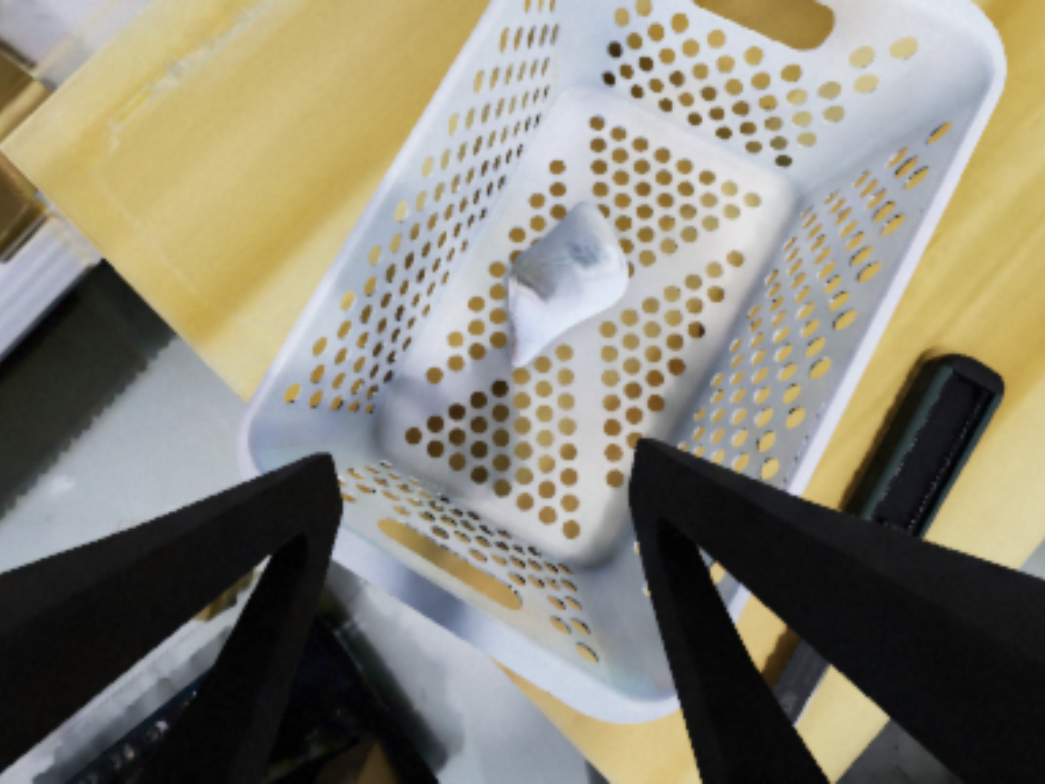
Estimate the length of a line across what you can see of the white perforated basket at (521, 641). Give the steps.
Physical size ≈ 18.0 cm
Opposite edges: (405, 143), (848, 399)
Size in the image = √((848 - 405)² + (399 - 143)²) = 512 px
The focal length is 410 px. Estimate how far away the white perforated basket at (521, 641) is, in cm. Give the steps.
Distance from the camera = focal length × physical size / size in the image = 410 × 18.0 / 512 = 14.4 cm
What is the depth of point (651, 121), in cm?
23.7
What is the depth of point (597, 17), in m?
0.205
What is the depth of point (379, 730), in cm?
59.3
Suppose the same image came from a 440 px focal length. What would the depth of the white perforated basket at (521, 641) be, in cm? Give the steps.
Distance from the camera = focal length × physical size / size in the image = 440 × 18.0 / 512 = 15.5 cm
